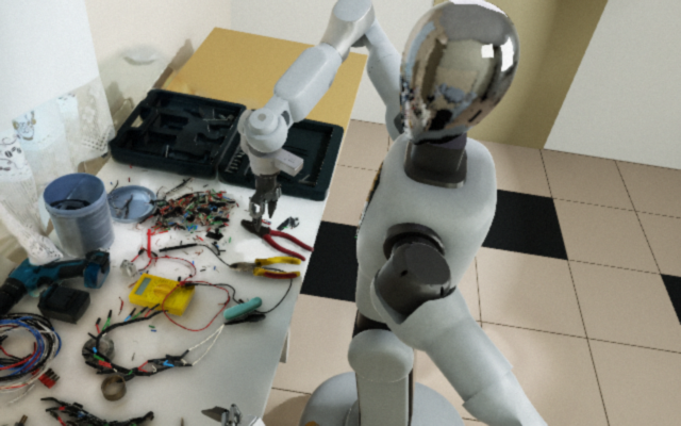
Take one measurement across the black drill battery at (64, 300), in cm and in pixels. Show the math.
Physical size ~ 7.2 cm
Opposite edges: (59, 320), (69, 287)
Apparent size = sqrt((69 - 59)**2 + (320 - 287)**2) = 34 px
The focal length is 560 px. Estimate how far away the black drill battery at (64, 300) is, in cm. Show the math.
Distance from the camera = focal length * physical size / apparent size = 560 * 7.2 / 34 = 118.6 cm
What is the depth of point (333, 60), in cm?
128.9
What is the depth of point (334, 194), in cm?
296.0
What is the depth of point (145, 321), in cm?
125.8
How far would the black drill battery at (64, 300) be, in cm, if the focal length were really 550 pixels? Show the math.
Distance from the camera = focal length * physical size / apparent size = 550 * 7.2 / 34 = 116.5 cm
